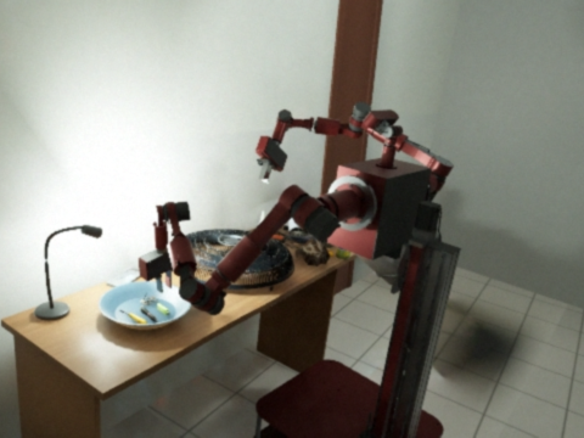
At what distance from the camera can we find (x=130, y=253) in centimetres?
202.4

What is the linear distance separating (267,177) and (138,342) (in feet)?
2.723

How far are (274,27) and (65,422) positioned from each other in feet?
6.102

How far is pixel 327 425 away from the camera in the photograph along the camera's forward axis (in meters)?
1.927

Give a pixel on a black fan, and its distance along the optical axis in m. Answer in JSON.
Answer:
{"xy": [268, 263], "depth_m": 1.973}

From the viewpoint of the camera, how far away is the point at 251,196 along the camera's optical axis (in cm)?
257.6

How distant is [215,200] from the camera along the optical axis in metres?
2.361

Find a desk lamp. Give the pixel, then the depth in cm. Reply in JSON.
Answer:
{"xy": [54, 307], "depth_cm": 160.4}

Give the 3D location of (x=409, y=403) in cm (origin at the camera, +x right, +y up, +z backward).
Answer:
(40.9, -64.4, -176.8)

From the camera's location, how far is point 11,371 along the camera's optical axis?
1726 millimetres

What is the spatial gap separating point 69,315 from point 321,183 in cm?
184.8

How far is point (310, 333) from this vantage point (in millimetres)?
2673

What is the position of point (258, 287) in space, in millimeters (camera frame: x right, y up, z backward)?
(-129, -263, -1904)

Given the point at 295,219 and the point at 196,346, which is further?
the point at 196,346

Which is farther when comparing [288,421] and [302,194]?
[288,421]

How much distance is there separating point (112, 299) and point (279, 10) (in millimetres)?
1530

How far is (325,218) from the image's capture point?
1369 mm

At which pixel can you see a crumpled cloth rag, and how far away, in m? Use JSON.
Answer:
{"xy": [309, 253], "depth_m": 2.201}

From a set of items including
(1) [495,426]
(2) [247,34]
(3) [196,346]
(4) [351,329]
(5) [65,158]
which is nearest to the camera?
(3) [196,346]

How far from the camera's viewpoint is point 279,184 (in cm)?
275.1
